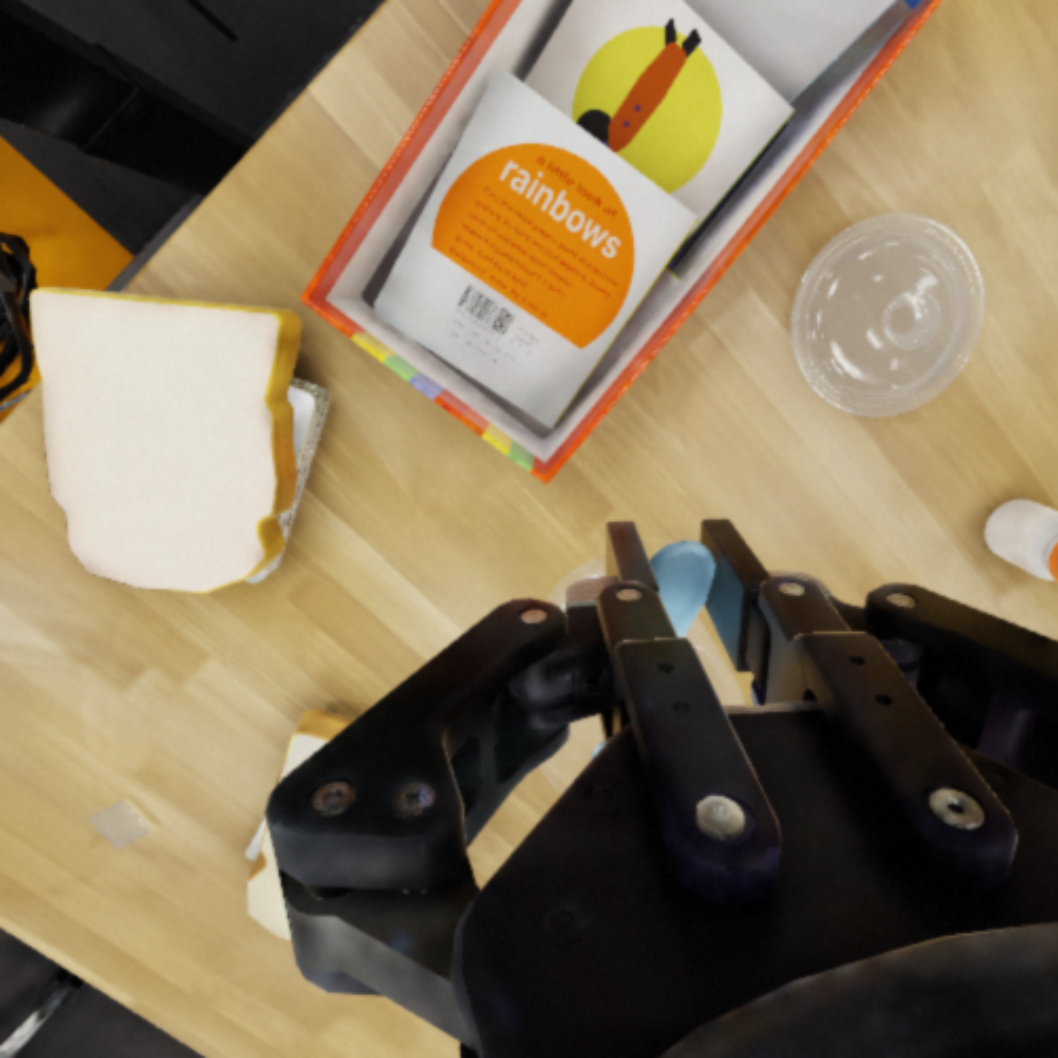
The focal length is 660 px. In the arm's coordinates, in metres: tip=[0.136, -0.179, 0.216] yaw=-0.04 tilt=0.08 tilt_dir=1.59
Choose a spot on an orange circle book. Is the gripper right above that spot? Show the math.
Orange circle book: at (573, 252)
Spot straight below the gripper: (606, 434)
Gap right in the picture ≈ -0.018 m
Gap up in the picture ≈ 0.082 m
Picture right, in the arm's axes = (cos(yaw), sin(yaw)) = (cos(-0.04), sin(-0.04)) = (0.999, -0.040)
Picture up, in the arm's axes = (-sin(yaw), cos(yaw)) = (0.040, 0.999)
Move = gap right × picture right + gap up × picture up = -0.018 × (0.999, -0.040) + 0.082 × (0.040, 0.999) = (-0.015, 0.083) m
New position = tip + move = (0.136, -0.179) + (-0.015, 0.083) = (0.121, -0.096) m
Length of the move = √((-0.015)² + 0.083²) = 0.084 m
Lined up (within 0.02 m)? 0.084 ≥ 0.02, so no
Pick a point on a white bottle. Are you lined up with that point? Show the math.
White bottle: at (1021, 526)
Spot straight below the gripper: (606, 434)
Gap right in the picture ≈ 0.205 m
Gap up in the picture ≈ -0.048 m
Picture right, in the arm's axes = (cos(yaw), sin(yaw)) = (cos(-0.04), sin(-0.04)) = (0.999, -0.040)
Picture up, in the arm's axes = (-sin(yaw), cos(yaw)) = (0.040, 0.999)
Move = gap right × picture right + gap up × picture up = 0.205 × (0.999, -0.040) + (-0.048) × (0.040, 0.999) = (0.203, -0.056) m
New position = tip + move = (0.136, -0.179) + (0.203, -0.056) = (0.339, -0.235) m
Length of the move = √(0.203² + (-0.056)²) = 0.211 m
Lined up (within 0.02 m)? 0.211 ≥ 0.02, so no
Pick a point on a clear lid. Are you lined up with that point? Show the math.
Clear lid: at (854, 319)
Spot straight below the gripper: (606, 434)
Gap right in the picture ≈ 0.113 m
Gap up in the picture ≈ 0.054 m
Picture right, in the arm's axes = (cos(yaw), sin(yaw)) = (cos(-0.04), sin(-0.04)) = (0.999, -0.040)
Picture up, in the arm's axes = (-sin(yaw), cos(yaw)) = (0.040, 0.999)
Move = gap right × picture right + gap up × picture up = 0.113 × (0.999, -0.040) + 0.054 × (0.040, 0.999) = (0.115, 0.049) m
New position = tip + move = (0.136, -0.179) + (0.115, 0.049) = (0.251, -0.130) m
Length of the move = √(0.115² + 0.049²) = 0.125 m
Lined up (within 0.02 m)? 0.125 ≥ 0.02, so no
